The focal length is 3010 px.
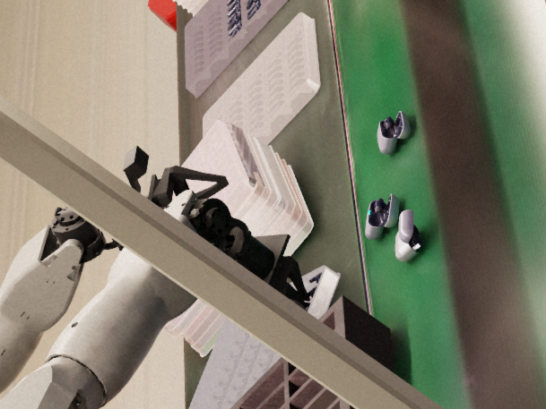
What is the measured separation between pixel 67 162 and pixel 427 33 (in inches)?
76.89

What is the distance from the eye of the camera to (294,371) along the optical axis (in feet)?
12.674

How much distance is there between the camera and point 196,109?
506.6 centimetres

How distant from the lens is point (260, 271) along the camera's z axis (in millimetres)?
4043

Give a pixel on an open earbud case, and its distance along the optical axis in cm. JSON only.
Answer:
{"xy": [401, 129], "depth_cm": 425.9}

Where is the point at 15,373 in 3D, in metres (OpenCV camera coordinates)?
(-0.373, 0.246, 4.356)

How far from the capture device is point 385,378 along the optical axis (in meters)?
2.652

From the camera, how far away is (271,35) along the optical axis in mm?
4978

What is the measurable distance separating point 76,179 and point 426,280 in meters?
1.435

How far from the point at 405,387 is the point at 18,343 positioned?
5.602 ft

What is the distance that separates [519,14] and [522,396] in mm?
836

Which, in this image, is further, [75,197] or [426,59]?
[426,59]

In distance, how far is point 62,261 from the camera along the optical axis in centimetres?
420.9

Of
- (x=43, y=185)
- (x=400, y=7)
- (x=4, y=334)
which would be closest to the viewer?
(x=43, y=185)

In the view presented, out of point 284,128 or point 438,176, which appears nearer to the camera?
point 438,176

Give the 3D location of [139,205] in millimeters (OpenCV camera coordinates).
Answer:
(-114, 1, 2556)

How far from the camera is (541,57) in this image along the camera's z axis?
158.70 inches

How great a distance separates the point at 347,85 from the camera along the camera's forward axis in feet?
14.977
